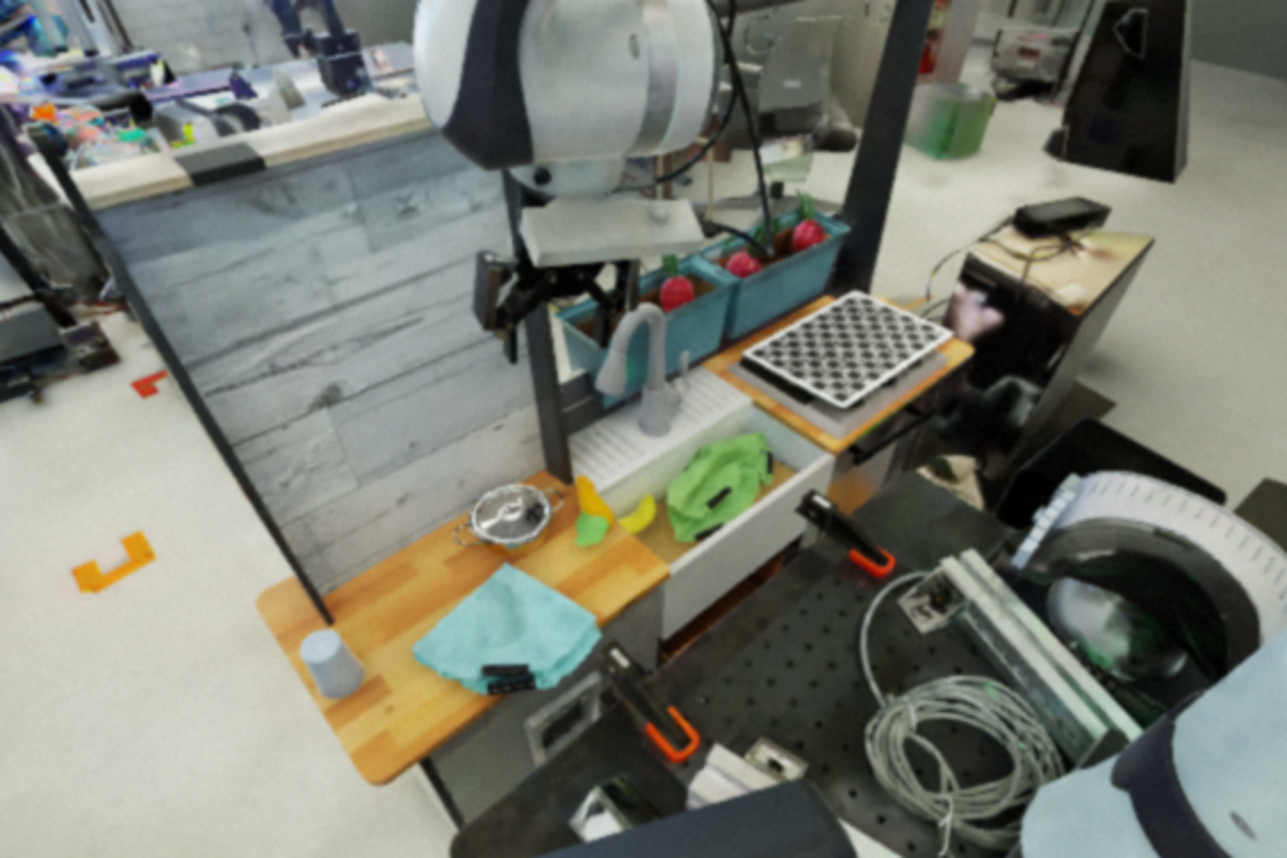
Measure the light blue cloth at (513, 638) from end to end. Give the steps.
Real size ≈ 14.6 cm
Endpoints: (462, 686), (562, 594)
Apparent size = √((562 - 462)² + (686 - 594)²) = 136 px
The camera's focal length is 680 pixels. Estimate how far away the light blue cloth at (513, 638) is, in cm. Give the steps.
Depth = focal length × real size / apparent size = 680 × 14.6 / 136 = 73.0 cm
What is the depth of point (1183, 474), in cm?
156.1
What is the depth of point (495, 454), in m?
0.869
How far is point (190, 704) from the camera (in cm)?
130.1
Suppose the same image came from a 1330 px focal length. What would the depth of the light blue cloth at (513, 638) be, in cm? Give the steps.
Depth = focal length × real size / apparent size = 1330 × 14.6 / 136 = 142.8 cm
